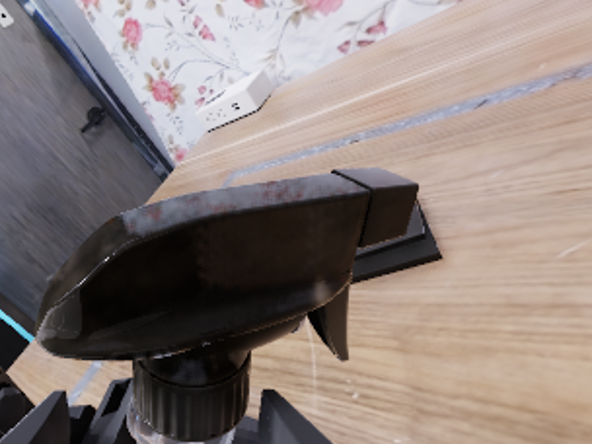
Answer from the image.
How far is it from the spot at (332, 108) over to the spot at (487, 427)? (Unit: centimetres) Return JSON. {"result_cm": 45.1}
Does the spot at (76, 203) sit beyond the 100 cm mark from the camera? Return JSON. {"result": true}
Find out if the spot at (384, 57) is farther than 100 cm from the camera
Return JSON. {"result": false}
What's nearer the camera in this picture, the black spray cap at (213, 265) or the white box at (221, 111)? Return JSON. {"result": "black spray cap"}
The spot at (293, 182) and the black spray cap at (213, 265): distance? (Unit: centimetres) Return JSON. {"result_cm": 3.0}
